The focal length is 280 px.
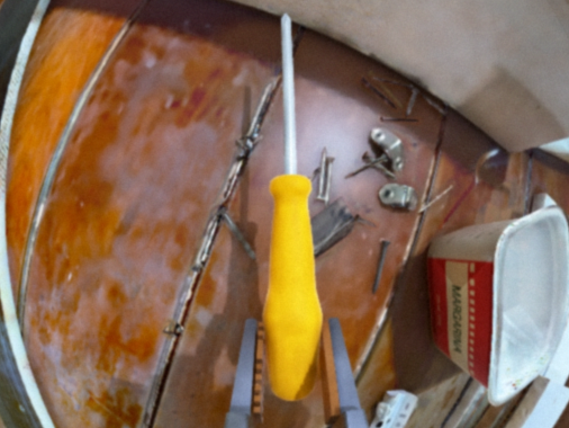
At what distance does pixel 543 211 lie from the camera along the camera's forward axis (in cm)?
11.1

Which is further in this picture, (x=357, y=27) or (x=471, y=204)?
(x=471, y=204)

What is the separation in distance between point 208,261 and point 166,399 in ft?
0.375

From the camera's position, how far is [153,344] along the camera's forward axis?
0.161 m

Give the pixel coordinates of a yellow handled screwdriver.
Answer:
[286, 353]

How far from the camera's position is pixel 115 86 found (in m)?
0.160

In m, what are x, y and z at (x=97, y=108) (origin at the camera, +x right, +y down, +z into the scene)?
(-0.136, -0.075, 0.158)

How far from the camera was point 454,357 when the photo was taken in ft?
0.502

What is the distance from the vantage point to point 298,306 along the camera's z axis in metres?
0.095

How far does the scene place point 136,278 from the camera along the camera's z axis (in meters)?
0.161

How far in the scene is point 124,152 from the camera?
161mm

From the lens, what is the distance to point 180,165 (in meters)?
0.166

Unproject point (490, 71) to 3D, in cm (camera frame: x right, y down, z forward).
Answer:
(14.1, -9.4, 13.3)

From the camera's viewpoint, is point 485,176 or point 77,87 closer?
point 77,87

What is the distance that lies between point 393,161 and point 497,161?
126 mm

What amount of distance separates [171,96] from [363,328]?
0.209 metres

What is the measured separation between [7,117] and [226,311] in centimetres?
24.3

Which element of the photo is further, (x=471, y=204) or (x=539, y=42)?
(x=471, y=204)

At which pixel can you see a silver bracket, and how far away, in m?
[393, 141], 0.175 m
